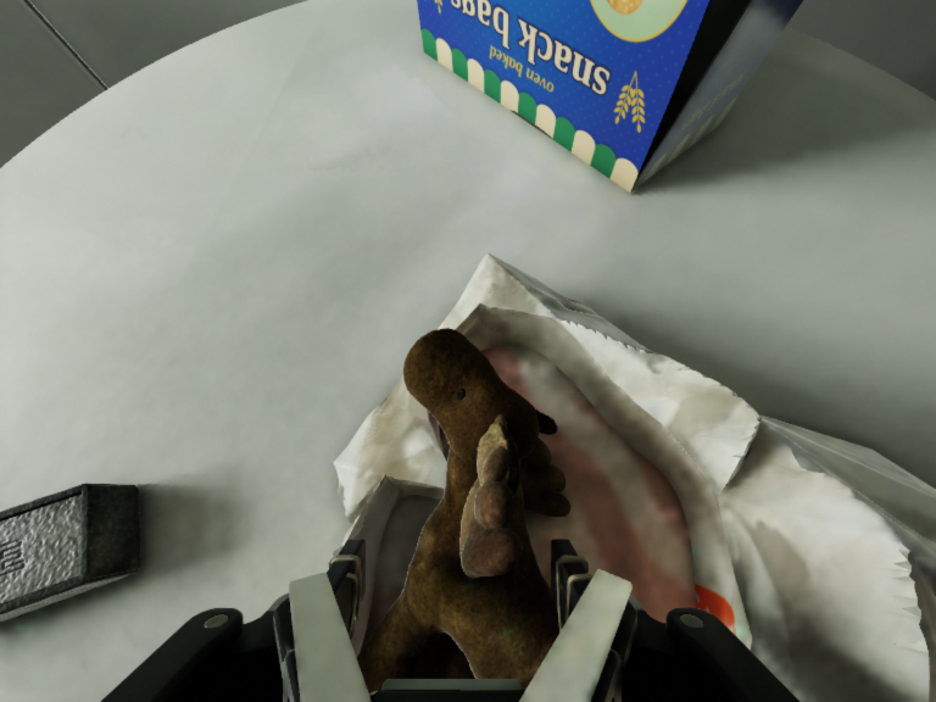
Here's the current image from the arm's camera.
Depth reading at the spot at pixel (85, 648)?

Approximately 19.8 cm

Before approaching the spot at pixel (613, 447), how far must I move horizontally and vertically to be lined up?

Right: 8.9 cm, up: 2.8 cm

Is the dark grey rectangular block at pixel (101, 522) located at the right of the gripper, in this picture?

Nope

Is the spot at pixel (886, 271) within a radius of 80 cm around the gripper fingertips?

Yep

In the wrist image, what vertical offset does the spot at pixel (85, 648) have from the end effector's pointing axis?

Down: 7.0 cm

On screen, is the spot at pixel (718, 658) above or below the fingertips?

Below

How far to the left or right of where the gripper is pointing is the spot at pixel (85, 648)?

Left: 19.4 cm

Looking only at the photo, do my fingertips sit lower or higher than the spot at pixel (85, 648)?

Higher

